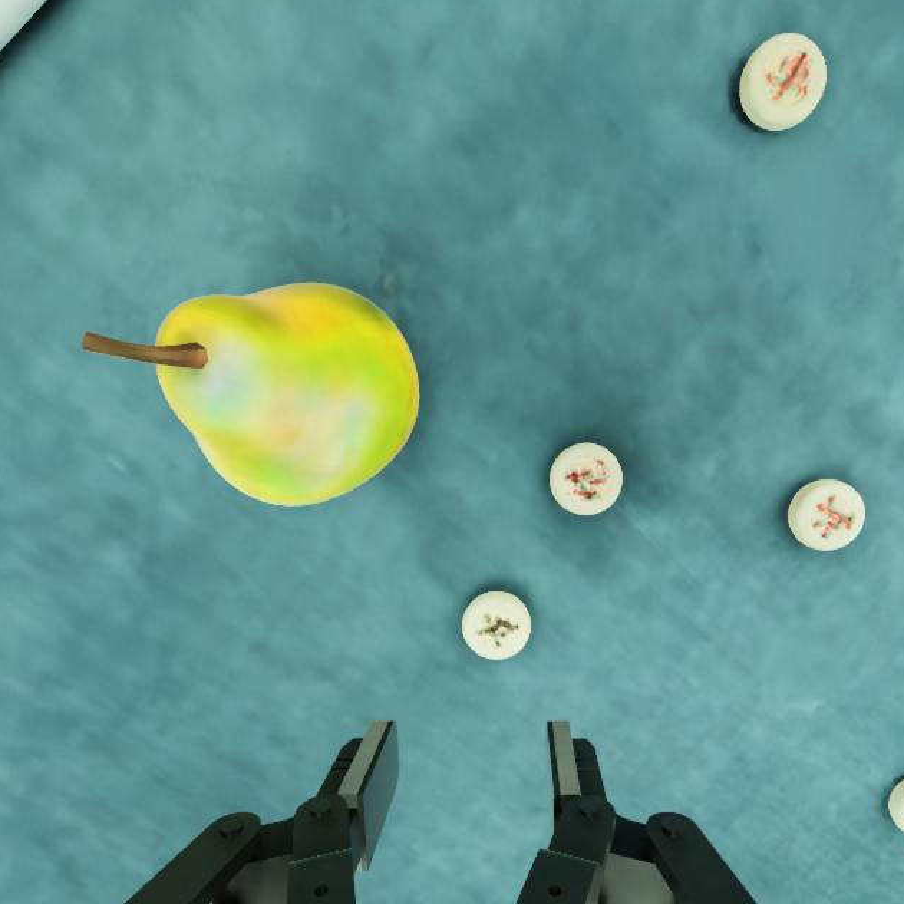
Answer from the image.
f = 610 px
Q: Distance between end-effector fingertips and the pear located at 326,425? Answer in a sentence.
A: The Euclidean distance from the gripper fingertips to the pear located at 326,425 is 10.6 centimetres.
Q: how much further forward from fingertips to the small cream disc located at 797,88
Answer in a sentence.
A: Along the gripper's pointing direction, the small cream disc located at 797,88 lies ahead of the fingertips by 5.3 centimetres.
Q: Next target pixel 326,148: what gripper-frame move gets the fingertips there? Answer in a sentence.
A: To land the fingertips on pixel 326,148, translate the gripper 5.1 centimetres left, 18.9 centimetres up and 6.2 centimetres forward.
Q: Gripper frame: the small cream disc located at 797,88's up/down offset from the tool axis? Answer in a sentence.
A: In the end effector frame, the vertical misalignment between the approach axis and the small cream disc located at 797,88 is 20.3 centimetres up.
Q: Is the gap between the fingertips and pixel 89,712 smaller than 40 centimetres? Answer yes or no.
A: yes
Q: how far left or right do the fingers have to go to be in line with the small cream disc located at 797,88
Answer in a sentence.
A: Compared with the fingertips, the small cream disc located at 797,88 sits off to the side by 10.4 centimetres right.
